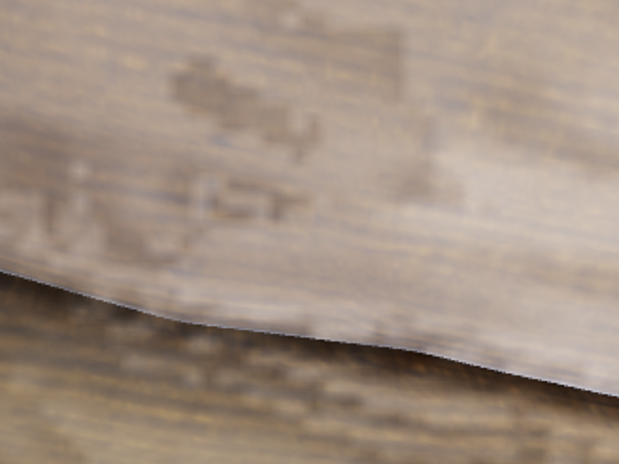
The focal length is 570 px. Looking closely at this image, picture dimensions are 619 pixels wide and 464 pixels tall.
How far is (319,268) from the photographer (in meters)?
0.11

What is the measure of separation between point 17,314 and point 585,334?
106 mm

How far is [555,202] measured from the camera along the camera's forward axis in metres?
0.10

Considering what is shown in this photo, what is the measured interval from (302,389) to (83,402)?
41 mm

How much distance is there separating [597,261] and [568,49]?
0.125ft

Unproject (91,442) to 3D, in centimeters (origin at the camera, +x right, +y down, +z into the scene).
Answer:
(-4.1, 4.0, 10.3)

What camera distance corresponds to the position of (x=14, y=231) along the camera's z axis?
10.0 cm

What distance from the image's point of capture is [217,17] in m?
0.10

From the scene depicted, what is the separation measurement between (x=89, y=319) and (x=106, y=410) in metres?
0.02

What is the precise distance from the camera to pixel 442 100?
0.10 m

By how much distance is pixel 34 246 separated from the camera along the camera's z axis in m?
0.10

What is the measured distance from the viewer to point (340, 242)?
0.343 ft

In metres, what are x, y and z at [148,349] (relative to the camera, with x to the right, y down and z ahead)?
(-0.031, 0.022, 0.105)

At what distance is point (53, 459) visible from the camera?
0.10 meters

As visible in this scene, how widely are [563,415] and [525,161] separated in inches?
2.18

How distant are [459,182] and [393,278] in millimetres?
21

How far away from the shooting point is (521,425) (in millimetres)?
116

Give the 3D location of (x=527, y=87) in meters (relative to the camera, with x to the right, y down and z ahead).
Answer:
(0.035, -0.024, 0.097)
